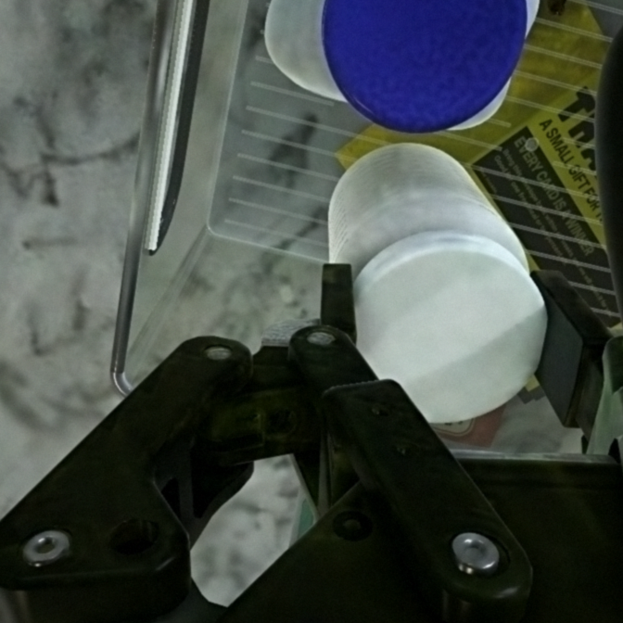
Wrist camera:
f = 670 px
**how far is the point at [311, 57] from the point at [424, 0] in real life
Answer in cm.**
Around 3.3 cm

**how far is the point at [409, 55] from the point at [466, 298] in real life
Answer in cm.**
Around 5.3 cm

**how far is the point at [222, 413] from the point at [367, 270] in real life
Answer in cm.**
Around 5.4 cm

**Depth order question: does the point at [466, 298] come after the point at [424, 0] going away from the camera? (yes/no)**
Yes

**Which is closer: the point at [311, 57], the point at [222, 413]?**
The point at [222, 413]

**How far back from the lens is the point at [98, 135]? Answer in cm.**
Around 27.5 cm

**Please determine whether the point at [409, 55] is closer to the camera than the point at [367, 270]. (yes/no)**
Yes

